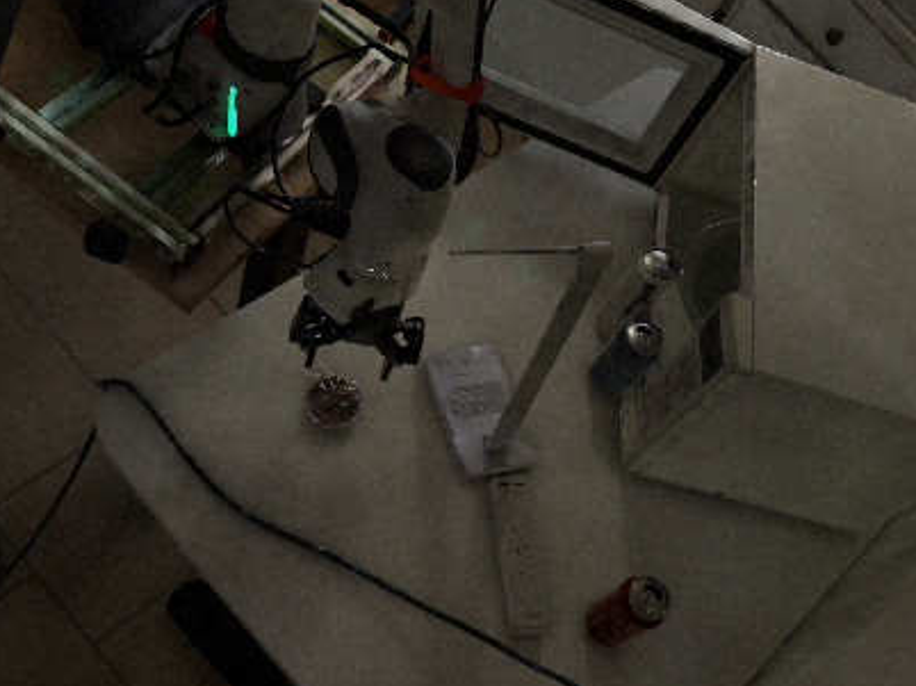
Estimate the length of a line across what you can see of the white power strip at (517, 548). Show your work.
True size ≈ 20.4 cm
Opposite edges: (507, 476), (530, 633)
Size in pixels = sqrt((530 - 507)^2 + (633 - 476)^2) = 159 px
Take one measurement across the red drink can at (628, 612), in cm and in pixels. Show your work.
True size ≈ 6.5 cm
Opposite edges: (614, 588), (642, 635)
Size in pixels = sqrt((642 - 614)^2 + (635 - 588)^2) = 55 px
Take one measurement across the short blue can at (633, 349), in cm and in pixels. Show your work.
True size ≈ 12.5 cm
Opposite edges: (597, 389), (656, 325)
Size in pixels = sqrt((656 - 597)^2 + (389 - 325)^2) = 87 px
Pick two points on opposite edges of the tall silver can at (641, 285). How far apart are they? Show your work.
True size ≈ 15.2 cm
Opposite edges: (603, 330), (670, 253)
Size in pixels = sqrt((670 - 603)^2 + (330 - 253)^2) = 102 px
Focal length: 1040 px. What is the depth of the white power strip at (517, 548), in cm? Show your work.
Depth = focal length * true size / size in pixels = 1040 * 20.4 / 159 = 133.4 cm
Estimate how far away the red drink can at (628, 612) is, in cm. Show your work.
Depth = focal length * true size / size in pixels = 1040 * 6.5 / 55 = 122.9 cm
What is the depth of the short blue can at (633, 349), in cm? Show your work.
Depth = focal length * true size / size in pixels = 1040 * 12.5 / 87 = 149.4 cm
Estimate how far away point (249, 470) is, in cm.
126.5
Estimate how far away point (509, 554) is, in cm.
129.1
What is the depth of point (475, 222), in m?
1.527
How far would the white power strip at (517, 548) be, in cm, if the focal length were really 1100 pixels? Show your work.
Depth = focal length * true size / size in pixels = 1100 * 20.4 / 159 = 141.1 cm
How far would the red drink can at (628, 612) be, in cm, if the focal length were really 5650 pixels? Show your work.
Depth = focal length * true size / size in pixels = 5650 * 6.5 / 55 = 667.7 cm
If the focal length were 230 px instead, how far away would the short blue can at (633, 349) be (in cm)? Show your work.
Depth = focal length * true size / size in pixels = 230 * 12.5 / 87 = 33.0 cm
